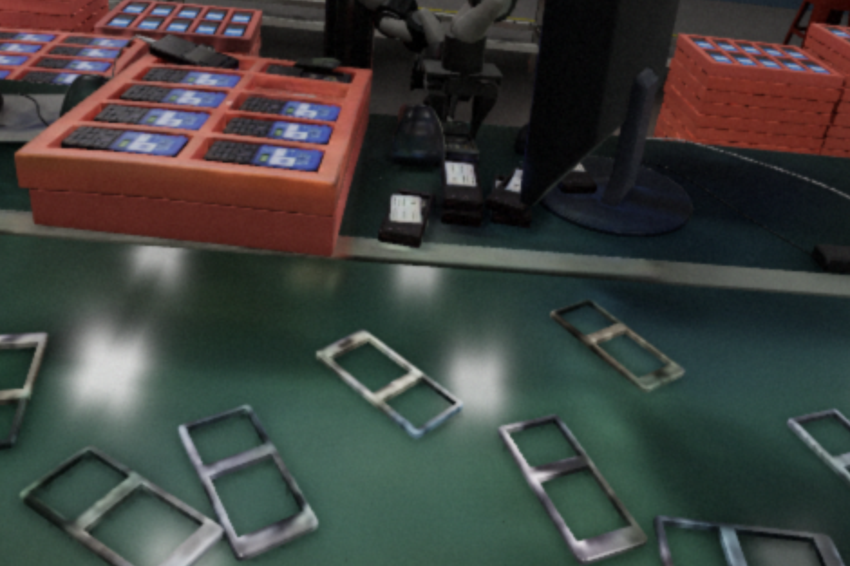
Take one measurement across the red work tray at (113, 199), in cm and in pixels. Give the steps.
True size ≈ 31.4 cm
Edge pixels: (45, 129), (355, 163)
Apparent size = sqrt((355 - 45)^2 + (163 - 129)^2) = 312 px
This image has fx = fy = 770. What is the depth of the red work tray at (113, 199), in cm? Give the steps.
Depth = focal length * true size / apparent size = 770 * 31.4 / 312 = 77.5 cm
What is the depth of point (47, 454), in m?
0.52
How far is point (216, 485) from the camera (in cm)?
51.2
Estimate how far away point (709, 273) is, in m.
0.83
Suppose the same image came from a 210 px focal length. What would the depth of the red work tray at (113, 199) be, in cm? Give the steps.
Depth = focal length * true size / apparent size = 210 * 31.4 / 312 = 21.1 cm
